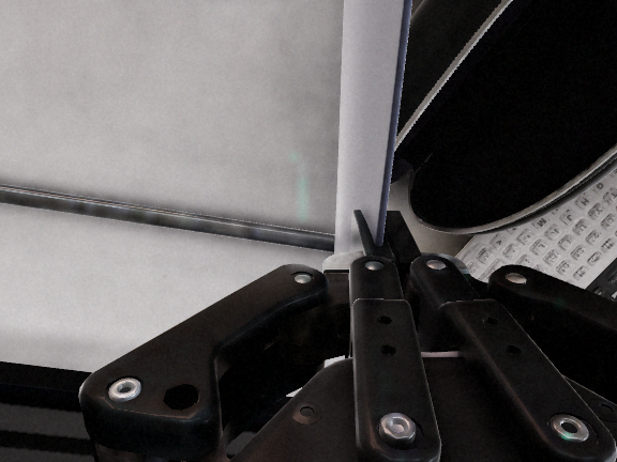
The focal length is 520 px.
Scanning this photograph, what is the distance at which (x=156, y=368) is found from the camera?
0.090 metres

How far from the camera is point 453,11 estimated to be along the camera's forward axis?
17.1 centimetres

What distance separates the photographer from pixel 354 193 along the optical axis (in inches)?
7.03

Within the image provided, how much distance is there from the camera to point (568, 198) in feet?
0.646

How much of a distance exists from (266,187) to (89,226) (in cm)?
11.2

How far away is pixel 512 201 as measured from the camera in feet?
0.724

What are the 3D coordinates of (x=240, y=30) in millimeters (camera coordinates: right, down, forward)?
(-36, -106, 272)

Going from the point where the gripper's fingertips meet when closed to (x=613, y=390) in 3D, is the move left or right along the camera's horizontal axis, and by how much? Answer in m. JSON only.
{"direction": "right", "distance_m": 0.047}

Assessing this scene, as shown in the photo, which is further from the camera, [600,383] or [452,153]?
[452,153]

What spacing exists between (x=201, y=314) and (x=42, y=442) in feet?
0.758

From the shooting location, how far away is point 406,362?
3.39 inches

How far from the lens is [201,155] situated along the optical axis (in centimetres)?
30.0

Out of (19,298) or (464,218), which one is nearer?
(464,218)

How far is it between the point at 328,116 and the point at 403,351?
219mm

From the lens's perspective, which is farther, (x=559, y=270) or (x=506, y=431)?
(x=559, y=270)

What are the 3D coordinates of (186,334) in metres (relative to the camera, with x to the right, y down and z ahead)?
(-0.023, 0.020, 0.100)

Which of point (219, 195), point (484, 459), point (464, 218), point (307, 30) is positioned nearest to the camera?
point (484, 459)

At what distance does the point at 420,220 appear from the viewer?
8.91 inches

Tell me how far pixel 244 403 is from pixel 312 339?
0.022 m

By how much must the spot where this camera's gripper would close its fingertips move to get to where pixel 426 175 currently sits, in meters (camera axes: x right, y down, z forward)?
(0.033, -0.027, 0.066)

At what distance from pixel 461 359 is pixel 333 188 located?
0.218m

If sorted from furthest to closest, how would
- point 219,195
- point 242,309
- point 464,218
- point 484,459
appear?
point 219,195
point 464,218
point 242,309
point 484,459

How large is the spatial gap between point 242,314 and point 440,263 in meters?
0.051

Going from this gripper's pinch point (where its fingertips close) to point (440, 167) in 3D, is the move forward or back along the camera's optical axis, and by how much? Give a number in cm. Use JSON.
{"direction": "forward", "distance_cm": 6.9}

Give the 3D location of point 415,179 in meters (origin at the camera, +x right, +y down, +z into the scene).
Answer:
(0.049, -0.024, 0.234)

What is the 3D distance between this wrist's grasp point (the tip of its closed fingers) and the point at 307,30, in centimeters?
14.8

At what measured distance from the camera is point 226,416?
107mm
